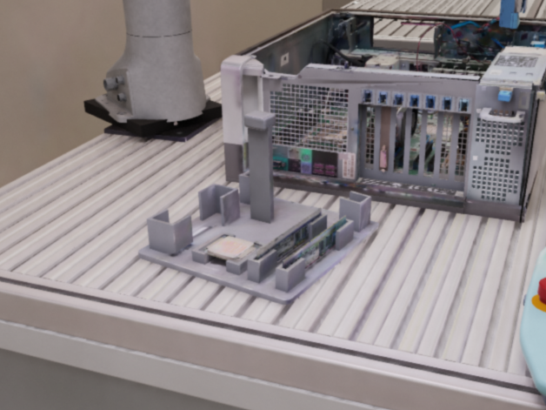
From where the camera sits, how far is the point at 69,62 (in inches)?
86.20

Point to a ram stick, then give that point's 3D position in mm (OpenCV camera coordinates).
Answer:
[328,237], at (62, 36, 848)

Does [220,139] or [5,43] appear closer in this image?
[220,139]

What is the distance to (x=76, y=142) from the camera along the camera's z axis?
2.27 metres

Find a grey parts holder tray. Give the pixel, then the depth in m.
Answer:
(236, 212), 0.942 m

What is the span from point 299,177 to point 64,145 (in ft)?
4.44

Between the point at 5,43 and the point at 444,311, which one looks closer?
the point at 444,311

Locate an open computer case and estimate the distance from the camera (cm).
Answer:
[482,69], 125.5 cm

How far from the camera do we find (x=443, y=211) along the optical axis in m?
0.97

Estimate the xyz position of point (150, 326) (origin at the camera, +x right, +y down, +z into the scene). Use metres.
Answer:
(-0.121, 0.121, 0.746)

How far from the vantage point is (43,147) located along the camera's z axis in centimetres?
212.8

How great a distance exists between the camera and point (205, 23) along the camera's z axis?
294.7 cm

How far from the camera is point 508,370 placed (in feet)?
2.17

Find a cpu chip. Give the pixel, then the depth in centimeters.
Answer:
(239, 250), 83.7 centimeters

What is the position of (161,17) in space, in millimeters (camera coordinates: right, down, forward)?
(-179, -300, 1206)

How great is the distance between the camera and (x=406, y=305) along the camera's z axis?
762mm

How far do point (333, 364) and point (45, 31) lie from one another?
1671mm

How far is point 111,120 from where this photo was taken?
1306 millimetres

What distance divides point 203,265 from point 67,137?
151.0cm

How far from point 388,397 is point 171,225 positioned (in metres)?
0.32

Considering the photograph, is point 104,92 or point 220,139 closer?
point 220,139
